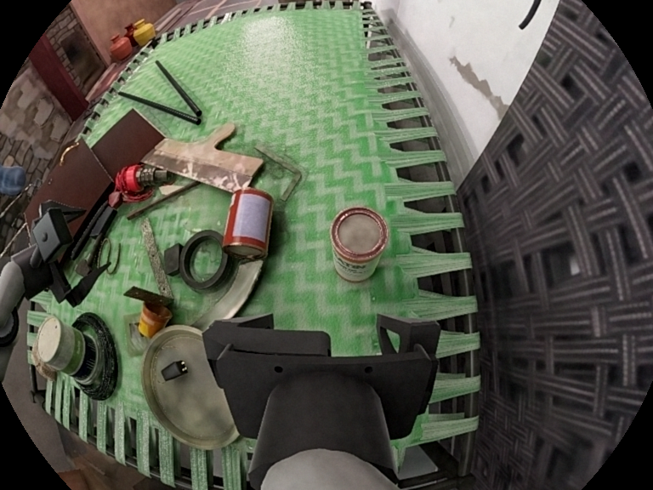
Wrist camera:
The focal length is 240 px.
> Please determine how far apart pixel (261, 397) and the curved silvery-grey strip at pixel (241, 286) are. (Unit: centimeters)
about 29.7 cm
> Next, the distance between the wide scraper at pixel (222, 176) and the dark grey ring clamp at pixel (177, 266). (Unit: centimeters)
about 19.9 cm
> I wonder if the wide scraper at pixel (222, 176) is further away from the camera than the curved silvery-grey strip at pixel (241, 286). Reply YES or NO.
YES
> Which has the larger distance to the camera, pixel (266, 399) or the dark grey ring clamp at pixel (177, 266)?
the dark grey ring clamp at pixel (177, 266)
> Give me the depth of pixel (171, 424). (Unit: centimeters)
about 28.8 cm
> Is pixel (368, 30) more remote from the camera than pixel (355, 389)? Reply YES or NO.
YES
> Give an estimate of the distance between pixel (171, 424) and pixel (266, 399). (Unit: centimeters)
about 39.3 cm
